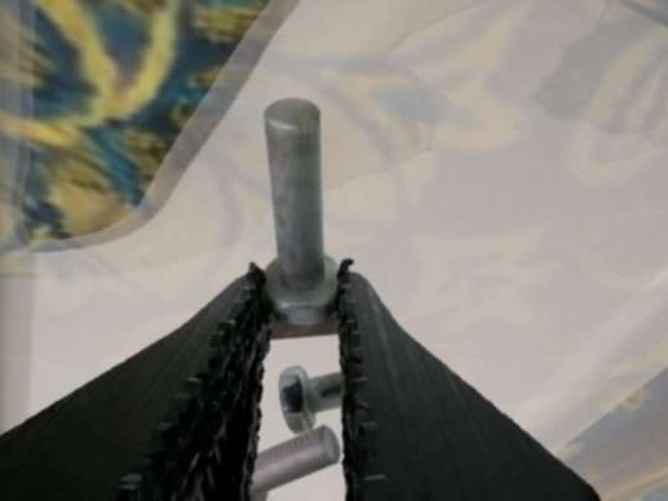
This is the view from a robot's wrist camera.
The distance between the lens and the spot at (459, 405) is 6.3 cm.
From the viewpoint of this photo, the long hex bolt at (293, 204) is 9.7 cm away.
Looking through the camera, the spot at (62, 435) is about 5.7 cm away.
